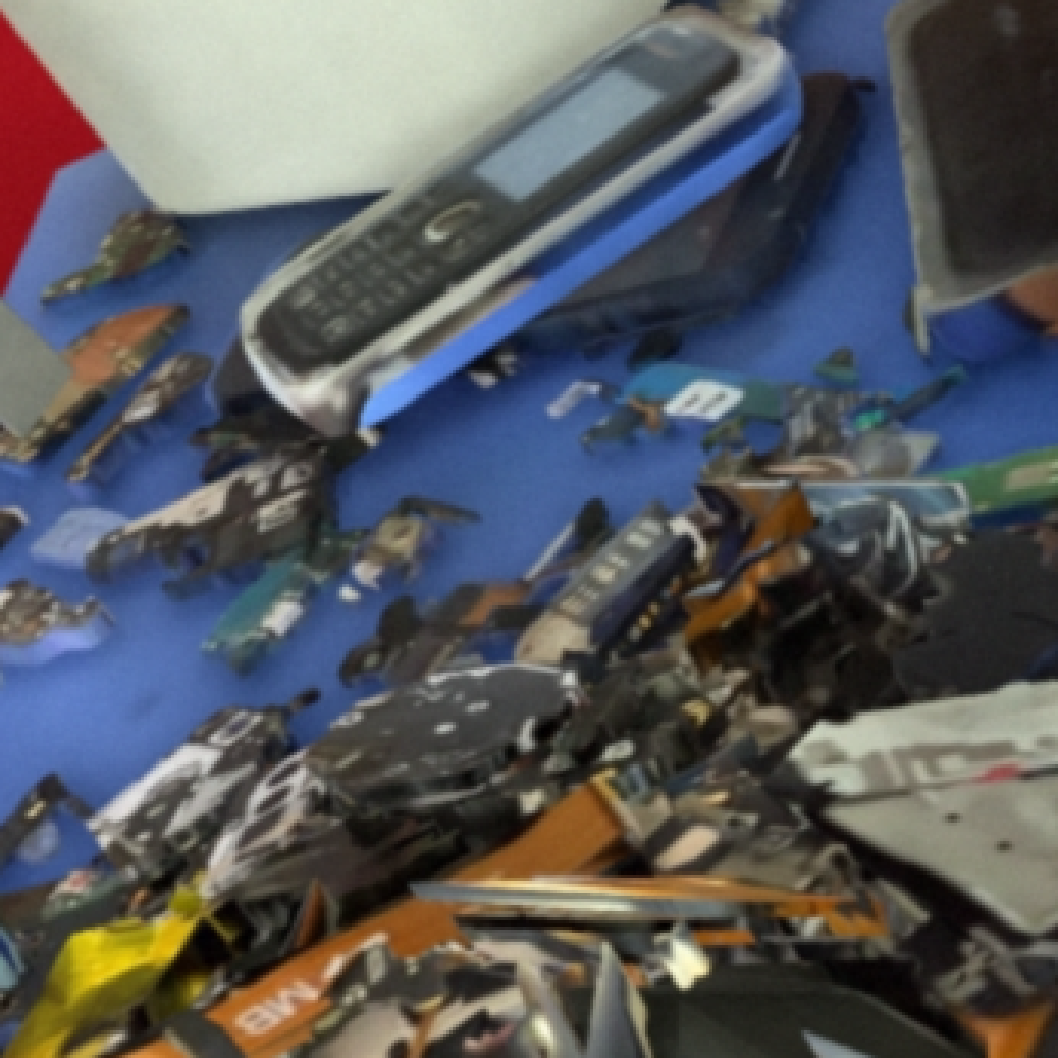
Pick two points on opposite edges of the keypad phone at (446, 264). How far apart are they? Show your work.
Physical span ≈ 12.2 cm
Opposite edges: (266, 389), (774, 40)
Span in pixels = √((774 − 266)² + (389 − 40)²) = 616 px
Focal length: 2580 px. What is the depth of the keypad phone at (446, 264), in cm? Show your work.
Depth = focal length × physical span / span in pixels = 2580 × 12.2 / 616 = 51.1 cm
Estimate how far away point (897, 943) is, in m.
0.29
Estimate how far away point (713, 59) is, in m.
0.52
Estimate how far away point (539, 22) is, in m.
0.58
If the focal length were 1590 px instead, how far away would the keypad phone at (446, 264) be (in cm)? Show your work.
Depth = focal length × physical span / span in pixels = 1590 × 12.2 / 616 = 31.5 cm
